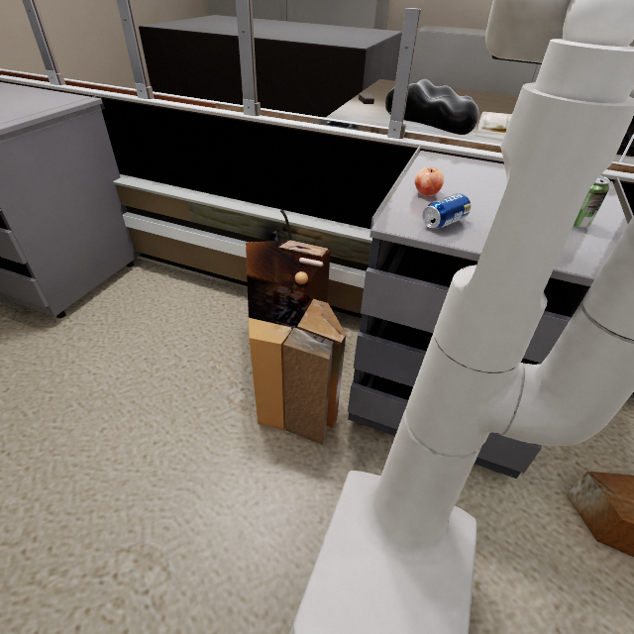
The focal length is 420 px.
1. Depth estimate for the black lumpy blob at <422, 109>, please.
The camera is 5.3 ft from the black lumpy blob at <422, 109>.
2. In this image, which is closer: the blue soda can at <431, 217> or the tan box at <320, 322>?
The blue soda can is closer.
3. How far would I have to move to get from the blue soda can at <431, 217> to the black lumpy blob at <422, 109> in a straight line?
That's roughly 2.7 ft.
